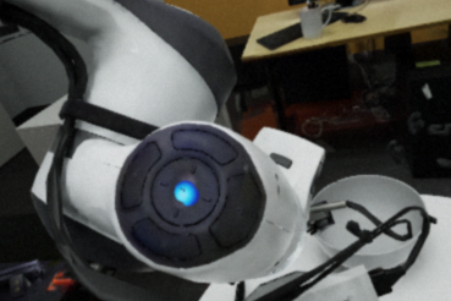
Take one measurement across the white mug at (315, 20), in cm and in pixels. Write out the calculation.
Real size ≈ 13.6 cm
Edges: (315, 5), (315, 39)
Apparent size = 39 - 5 = 34 px
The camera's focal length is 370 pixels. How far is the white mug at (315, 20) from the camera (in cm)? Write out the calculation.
Distance = focal length · real size / apparent size = 370 · 13.6 / 34 = 148.0 cm
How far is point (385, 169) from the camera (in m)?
1.88
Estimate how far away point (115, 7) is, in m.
0.23
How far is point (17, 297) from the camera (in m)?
0.60
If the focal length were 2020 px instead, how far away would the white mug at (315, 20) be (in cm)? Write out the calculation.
Distance = focal length · real size / apparent size = 2020 · 13.6 / 34 = 808.0 cm
